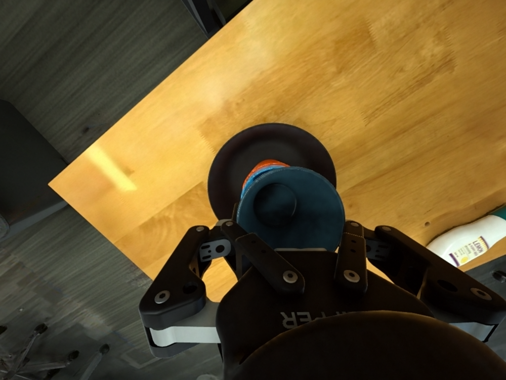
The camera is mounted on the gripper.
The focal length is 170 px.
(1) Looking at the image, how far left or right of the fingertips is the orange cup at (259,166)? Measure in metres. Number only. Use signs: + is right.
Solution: -0.018
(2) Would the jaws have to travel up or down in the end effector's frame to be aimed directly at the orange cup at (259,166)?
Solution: up
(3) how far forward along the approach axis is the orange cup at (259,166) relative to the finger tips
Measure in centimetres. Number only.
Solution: 3.7
